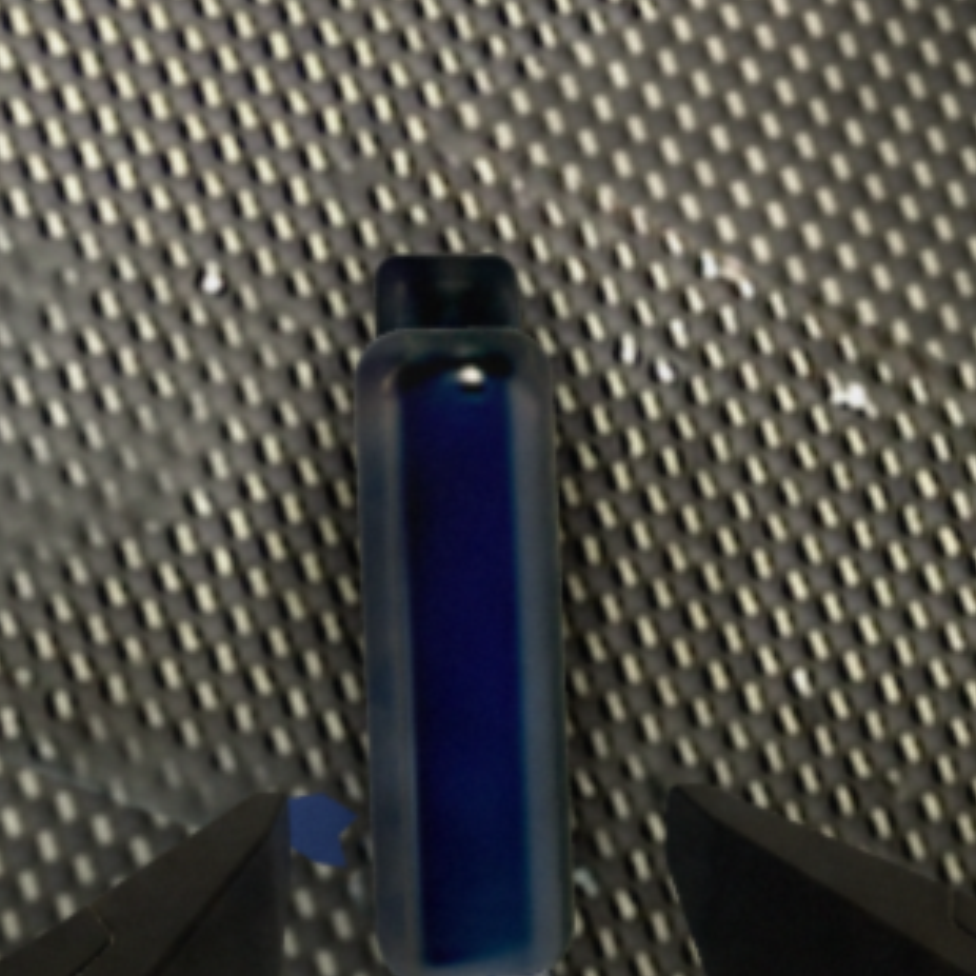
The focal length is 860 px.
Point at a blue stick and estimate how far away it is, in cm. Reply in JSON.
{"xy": [472, 879], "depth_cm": 11.5}
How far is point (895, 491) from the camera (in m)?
0.136
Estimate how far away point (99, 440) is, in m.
0.133
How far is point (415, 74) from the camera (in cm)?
13.8
